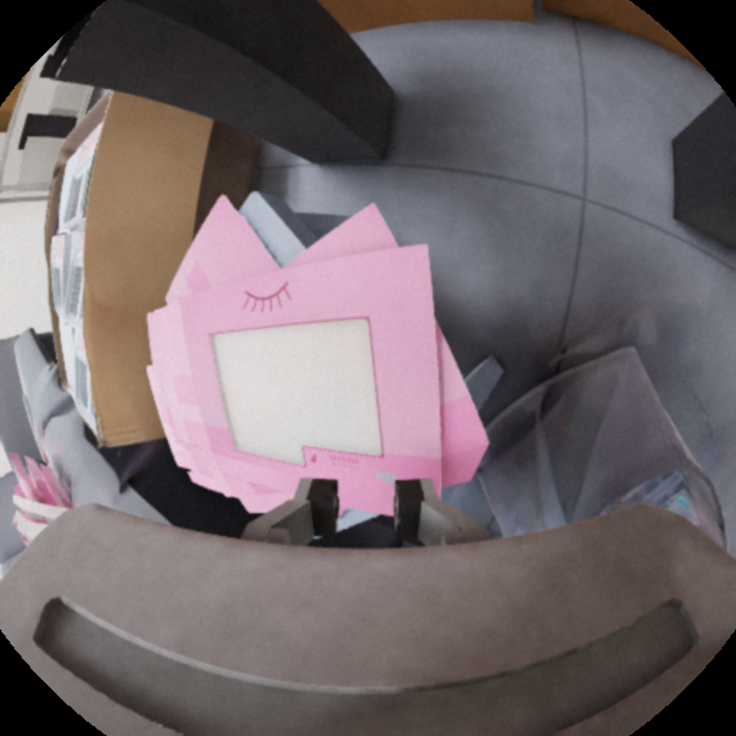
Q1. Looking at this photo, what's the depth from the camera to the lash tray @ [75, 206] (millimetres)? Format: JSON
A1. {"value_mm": 302}

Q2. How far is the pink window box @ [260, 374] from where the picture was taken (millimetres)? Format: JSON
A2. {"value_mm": 232}

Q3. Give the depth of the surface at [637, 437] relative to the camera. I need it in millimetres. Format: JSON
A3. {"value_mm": 182}

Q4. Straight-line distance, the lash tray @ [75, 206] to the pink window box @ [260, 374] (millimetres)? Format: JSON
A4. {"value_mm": 494}

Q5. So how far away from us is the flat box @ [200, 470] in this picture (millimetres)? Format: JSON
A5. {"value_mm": 363}

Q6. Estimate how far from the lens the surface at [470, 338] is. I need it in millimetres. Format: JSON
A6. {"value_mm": 451}

